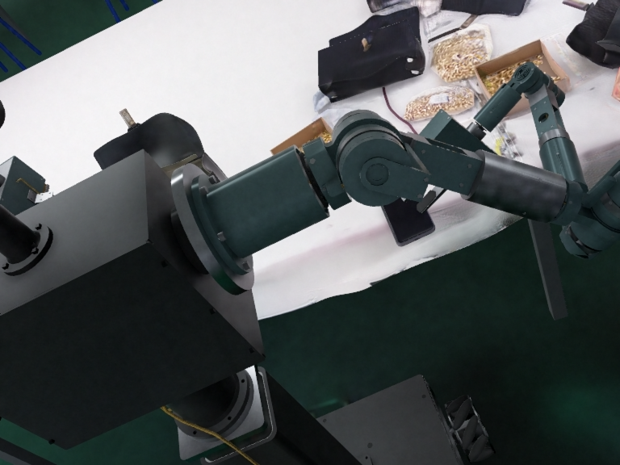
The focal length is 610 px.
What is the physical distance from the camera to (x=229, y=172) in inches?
60.65

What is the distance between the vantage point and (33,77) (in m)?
2.433

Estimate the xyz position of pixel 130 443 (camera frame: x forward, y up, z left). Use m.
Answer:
(2.116, -0.727, 0.618)

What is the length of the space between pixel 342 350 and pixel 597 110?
1116mm

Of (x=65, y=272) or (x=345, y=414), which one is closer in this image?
(x=65, y=272)

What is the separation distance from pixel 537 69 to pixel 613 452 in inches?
39.78

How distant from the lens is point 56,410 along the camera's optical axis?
0.778m

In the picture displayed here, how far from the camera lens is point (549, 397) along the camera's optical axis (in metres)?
1.649

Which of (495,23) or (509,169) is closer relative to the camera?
(509,169)

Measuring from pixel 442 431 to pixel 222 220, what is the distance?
0.970 meters

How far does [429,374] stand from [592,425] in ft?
1.495

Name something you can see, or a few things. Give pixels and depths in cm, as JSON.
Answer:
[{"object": "black handbag", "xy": [396, 51], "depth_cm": 143.9}]

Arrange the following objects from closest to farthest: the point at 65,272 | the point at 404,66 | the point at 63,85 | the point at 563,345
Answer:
the point at 65,272 → the point at 404,66 → the point at 563,345 → the point at 63,85

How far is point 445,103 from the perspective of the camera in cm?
133.9

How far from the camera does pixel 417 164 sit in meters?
0.667

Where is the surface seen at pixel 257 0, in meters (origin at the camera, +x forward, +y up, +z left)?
(2.051, 0.774, 0.174)

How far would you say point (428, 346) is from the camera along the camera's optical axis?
1884 mm

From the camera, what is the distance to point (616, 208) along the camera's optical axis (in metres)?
0.768
